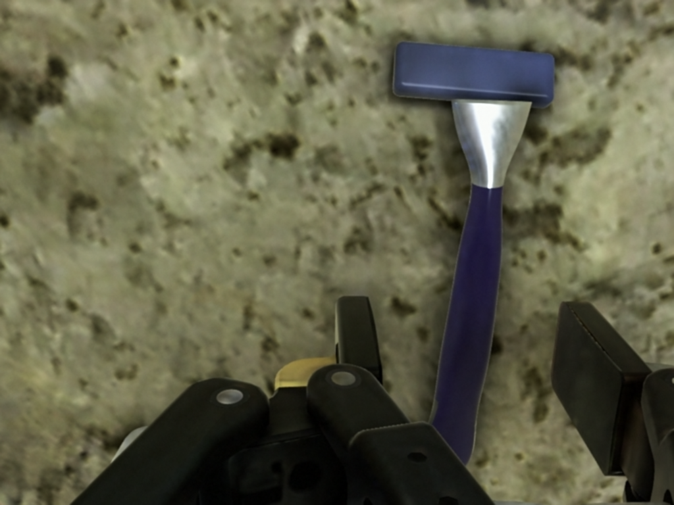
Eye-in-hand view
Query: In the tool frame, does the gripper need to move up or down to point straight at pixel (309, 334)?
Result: Down.
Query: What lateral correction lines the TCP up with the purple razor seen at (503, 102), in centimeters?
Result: 1.0 centimeters to the right.
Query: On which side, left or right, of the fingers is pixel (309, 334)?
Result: Left.
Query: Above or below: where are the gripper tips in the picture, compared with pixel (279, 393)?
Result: Above.
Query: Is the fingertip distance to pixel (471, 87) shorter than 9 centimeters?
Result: Yes.
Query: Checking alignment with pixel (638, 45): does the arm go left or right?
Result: Right.
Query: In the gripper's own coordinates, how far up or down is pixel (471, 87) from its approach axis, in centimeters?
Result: 5.3 centimeters up.
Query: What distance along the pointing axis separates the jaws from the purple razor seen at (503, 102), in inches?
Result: 0.7 inches.
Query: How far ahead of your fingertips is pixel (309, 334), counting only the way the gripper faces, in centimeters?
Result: 3.5 centimeters.
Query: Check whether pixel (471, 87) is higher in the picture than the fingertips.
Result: Yes.
